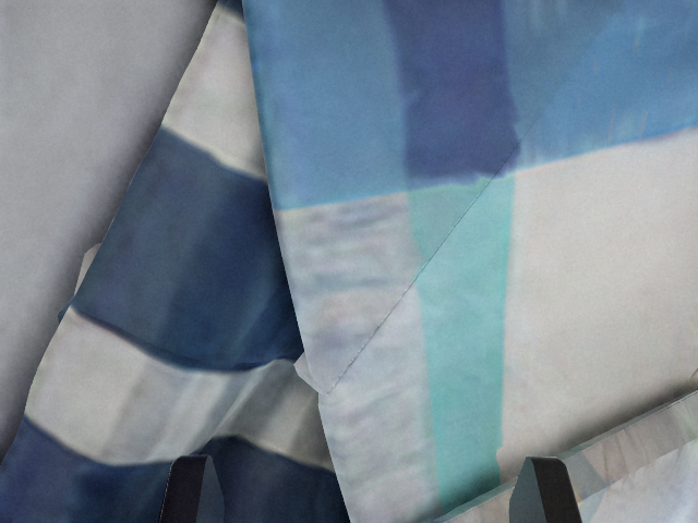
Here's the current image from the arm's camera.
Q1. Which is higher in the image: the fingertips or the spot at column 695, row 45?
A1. The spot at column 695, row 45

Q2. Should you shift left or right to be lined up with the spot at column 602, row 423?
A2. Right

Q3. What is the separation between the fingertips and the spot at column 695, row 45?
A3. Around 113 millimeters

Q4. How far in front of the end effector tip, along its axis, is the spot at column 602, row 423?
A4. Around 46 millimeters

